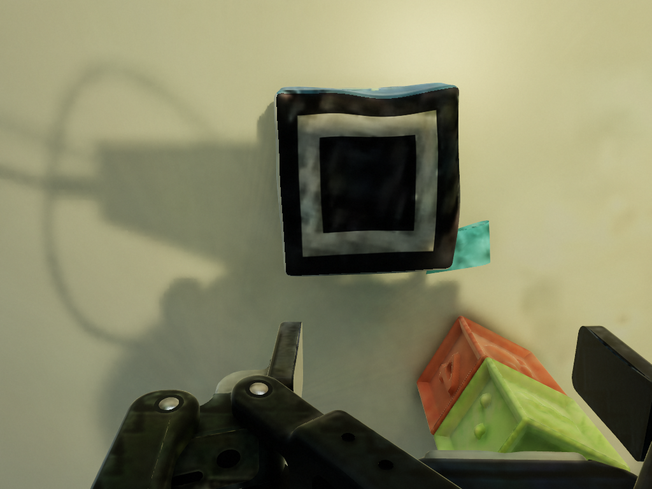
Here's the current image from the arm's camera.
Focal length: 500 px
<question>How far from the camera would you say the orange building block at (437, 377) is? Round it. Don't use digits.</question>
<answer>thirty-one centimetres</answer>
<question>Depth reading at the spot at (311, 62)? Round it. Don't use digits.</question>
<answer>twenty-seven centimetres</answer>
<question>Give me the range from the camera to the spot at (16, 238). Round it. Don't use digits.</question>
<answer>thirty centimetres</answer>
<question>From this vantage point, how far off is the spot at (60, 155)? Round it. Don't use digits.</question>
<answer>twenty-nine centimetres</answer>
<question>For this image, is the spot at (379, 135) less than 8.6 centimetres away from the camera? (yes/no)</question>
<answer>no</answer>
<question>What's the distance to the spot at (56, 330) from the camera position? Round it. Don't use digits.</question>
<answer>thirty-two centimetres</answer>
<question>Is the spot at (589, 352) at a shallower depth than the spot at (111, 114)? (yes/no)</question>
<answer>yes</answer>
